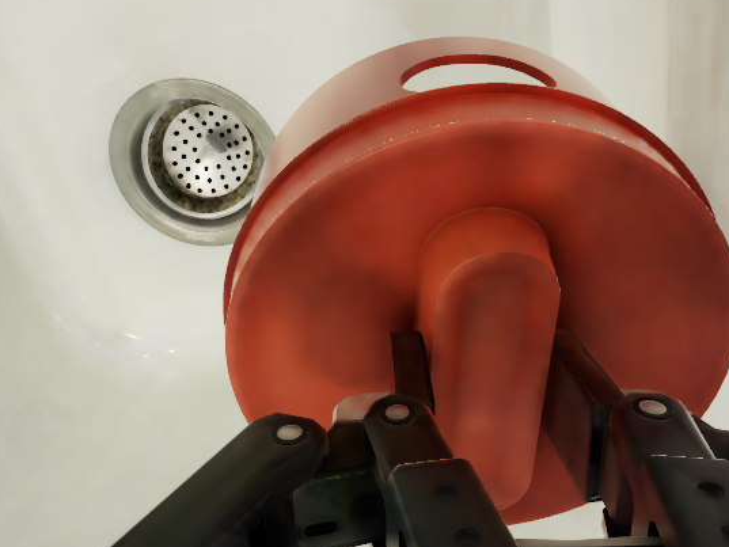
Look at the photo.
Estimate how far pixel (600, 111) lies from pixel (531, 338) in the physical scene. 49 mm.
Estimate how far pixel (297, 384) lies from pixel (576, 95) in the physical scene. 91 mm.
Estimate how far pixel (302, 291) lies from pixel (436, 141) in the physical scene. 46 mm.
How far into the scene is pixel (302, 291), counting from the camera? 160 mm.
